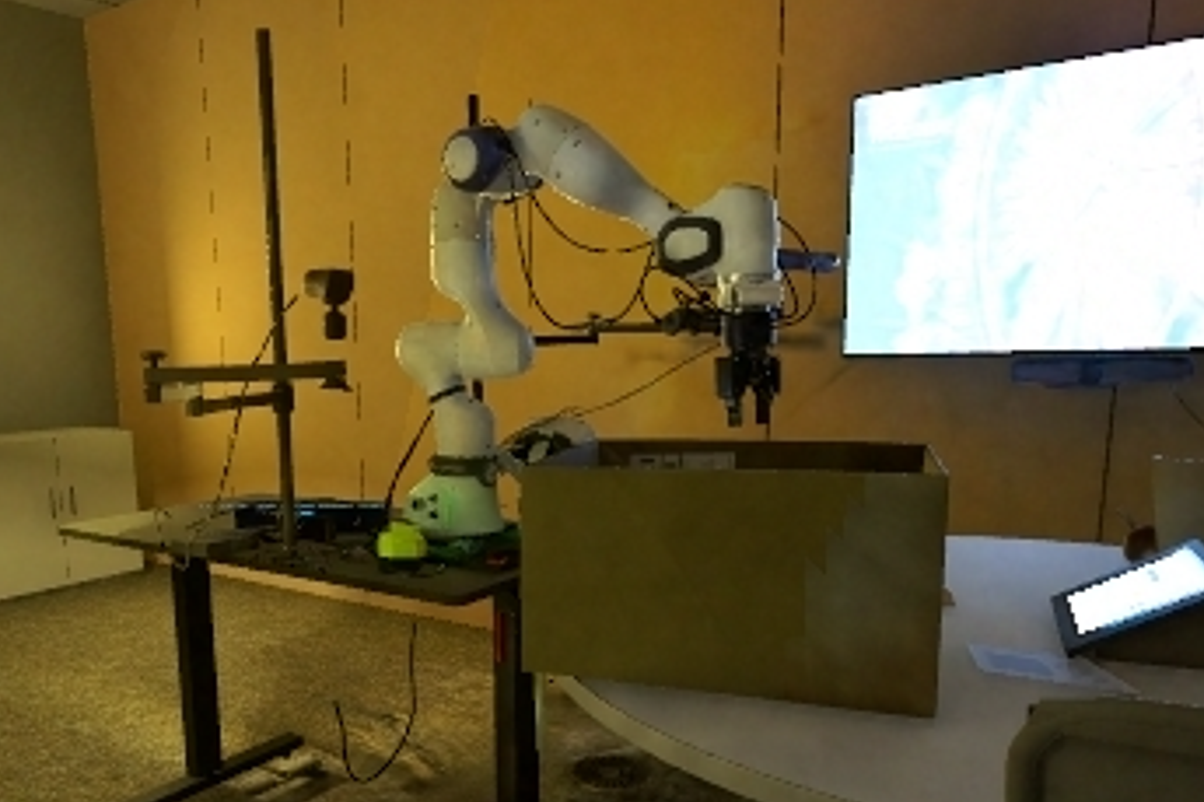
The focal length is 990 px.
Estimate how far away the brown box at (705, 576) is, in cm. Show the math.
True size ≈ 46.1 cm
Edges: (522, 573), (944, 580)
Size in pixels = sqrt((944 - 522)^2 + (580 - 573)^2) = 422 px
Distance from the camera = focal length * true size / size in pixels = 990 * 46.1 / 422 = 108.1 cm
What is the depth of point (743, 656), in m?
1.121
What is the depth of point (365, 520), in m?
2.059
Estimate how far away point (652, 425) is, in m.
3.318
